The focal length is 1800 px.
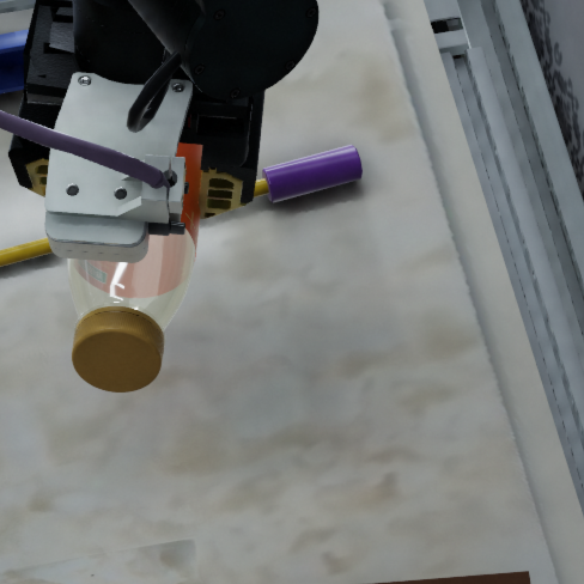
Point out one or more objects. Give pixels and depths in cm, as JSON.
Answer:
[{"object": "rod", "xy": [283, 184], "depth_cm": 96.4}]

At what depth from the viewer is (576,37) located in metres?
1.026

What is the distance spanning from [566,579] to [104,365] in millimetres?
277

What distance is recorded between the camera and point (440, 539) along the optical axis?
907mm

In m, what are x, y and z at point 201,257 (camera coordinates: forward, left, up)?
(0.963, 0.048, 0.018)

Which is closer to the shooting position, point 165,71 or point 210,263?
point 165,71

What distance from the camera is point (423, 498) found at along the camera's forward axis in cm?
91.5

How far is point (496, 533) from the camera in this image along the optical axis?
909 millimetres

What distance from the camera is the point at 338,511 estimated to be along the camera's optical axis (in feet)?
2.985

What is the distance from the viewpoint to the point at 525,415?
3.070ft

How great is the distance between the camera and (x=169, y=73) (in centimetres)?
67.3

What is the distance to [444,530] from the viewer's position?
0.909m

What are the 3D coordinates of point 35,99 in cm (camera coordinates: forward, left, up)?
(78.0, 11.1, 8.3)

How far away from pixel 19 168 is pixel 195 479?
19.6 centimetres

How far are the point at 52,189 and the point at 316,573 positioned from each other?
0.264m

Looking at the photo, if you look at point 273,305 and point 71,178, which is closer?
point 71,178

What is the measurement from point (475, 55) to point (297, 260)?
17.3 cm
